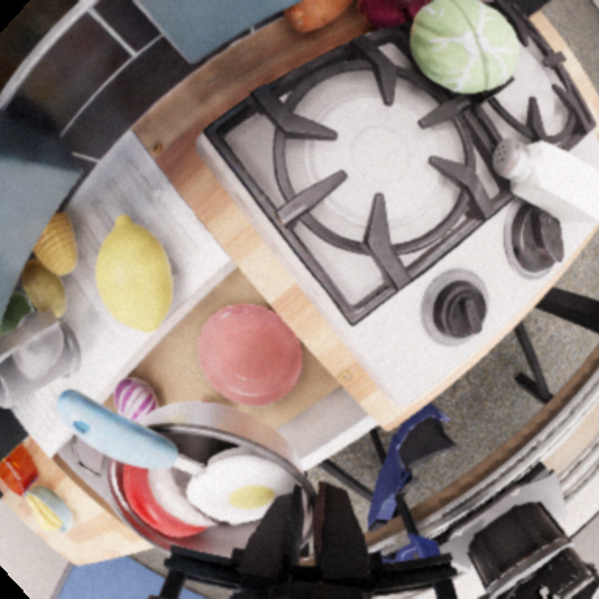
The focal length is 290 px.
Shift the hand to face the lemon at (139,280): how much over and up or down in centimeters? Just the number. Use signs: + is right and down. -8.3, -9.0
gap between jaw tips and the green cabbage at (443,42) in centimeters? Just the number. 21.2
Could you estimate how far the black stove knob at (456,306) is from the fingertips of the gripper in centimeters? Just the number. 12.5
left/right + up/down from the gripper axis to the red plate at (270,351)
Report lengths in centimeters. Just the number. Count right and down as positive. -4.5, -0.5
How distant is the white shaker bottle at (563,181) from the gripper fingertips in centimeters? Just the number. 20.6
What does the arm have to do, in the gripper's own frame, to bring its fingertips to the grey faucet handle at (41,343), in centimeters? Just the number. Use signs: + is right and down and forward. -15.9, -5.8, 1.9
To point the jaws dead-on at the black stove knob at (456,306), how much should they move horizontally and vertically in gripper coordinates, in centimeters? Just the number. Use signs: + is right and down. 7.9, -7.0
